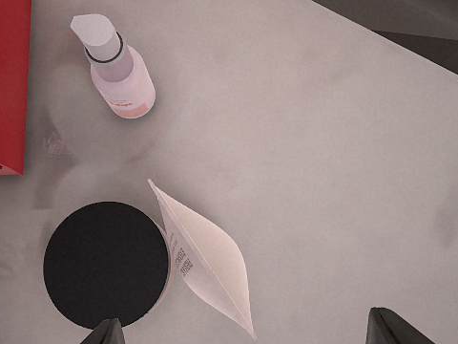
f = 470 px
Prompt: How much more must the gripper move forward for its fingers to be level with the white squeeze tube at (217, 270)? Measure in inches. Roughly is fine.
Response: 3 in.

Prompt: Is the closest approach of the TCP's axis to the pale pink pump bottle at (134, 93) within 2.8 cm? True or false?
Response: False.

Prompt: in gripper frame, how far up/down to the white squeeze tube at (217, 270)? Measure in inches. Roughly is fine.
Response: 2 in down.

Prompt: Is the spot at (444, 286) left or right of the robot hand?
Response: Right.

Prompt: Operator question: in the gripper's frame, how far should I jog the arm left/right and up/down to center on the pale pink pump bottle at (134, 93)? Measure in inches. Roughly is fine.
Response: 2 in left, then 1 in down.

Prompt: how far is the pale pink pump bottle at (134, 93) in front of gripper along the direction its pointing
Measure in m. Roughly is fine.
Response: 0.24 m.

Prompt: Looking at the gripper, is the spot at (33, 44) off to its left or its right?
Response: Left.

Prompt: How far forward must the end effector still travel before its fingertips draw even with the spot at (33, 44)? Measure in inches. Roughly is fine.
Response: 13 in.

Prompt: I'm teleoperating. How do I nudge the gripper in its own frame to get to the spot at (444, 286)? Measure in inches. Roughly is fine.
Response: 6 in right, then 6 in down, then 8 in forward.

